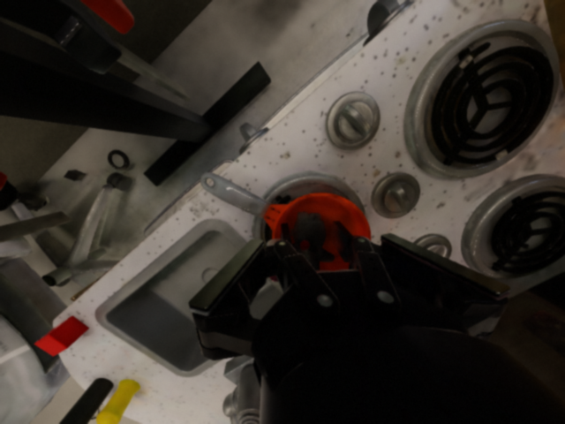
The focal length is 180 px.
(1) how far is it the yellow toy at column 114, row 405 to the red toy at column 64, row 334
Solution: 138 mm.
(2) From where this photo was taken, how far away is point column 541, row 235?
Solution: 215 mm.
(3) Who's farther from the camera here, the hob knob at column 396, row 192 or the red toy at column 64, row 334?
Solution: The red toy.
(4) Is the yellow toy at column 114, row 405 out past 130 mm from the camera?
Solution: Yes.
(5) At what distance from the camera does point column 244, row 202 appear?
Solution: 157 mm.
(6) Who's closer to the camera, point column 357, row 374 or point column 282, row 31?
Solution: Point column 357, row 374.
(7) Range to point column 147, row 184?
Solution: 757 mm.
